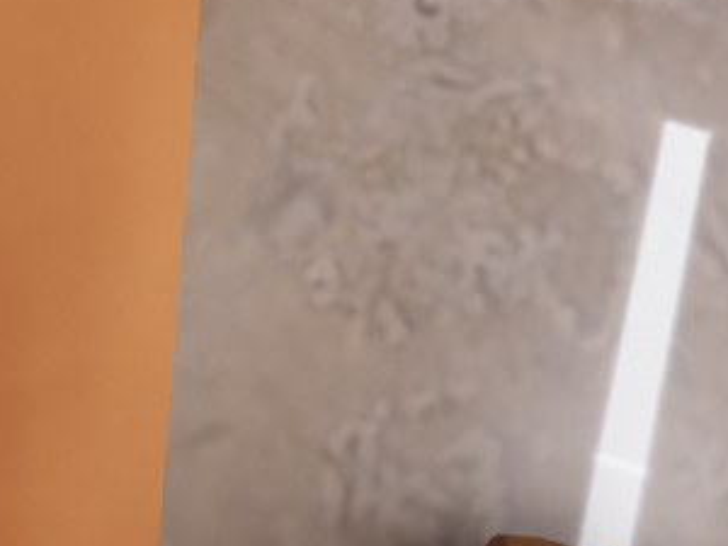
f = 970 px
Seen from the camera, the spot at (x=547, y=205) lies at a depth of 11.4 centimeters.
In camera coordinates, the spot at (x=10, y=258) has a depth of 10.0 centimeters.
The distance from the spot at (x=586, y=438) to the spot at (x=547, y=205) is 2.5 centimeters.
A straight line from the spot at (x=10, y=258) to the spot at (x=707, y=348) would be 7.6 centimeters long.
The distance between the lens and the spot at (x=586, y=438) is 10.9 centimeters.
